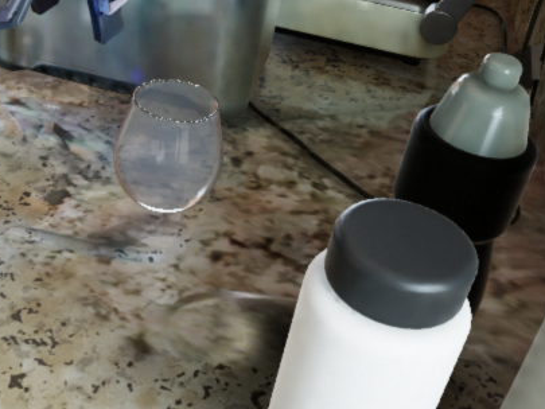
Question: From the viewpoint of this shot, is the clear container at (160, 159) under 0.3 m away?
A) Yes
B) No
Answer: B)

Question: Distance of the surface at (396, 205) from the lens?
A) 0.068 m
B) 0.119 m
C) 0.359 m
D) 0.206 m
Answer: C)

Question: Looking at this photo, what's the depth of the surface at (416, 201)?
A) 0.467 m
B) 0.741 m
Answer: A)

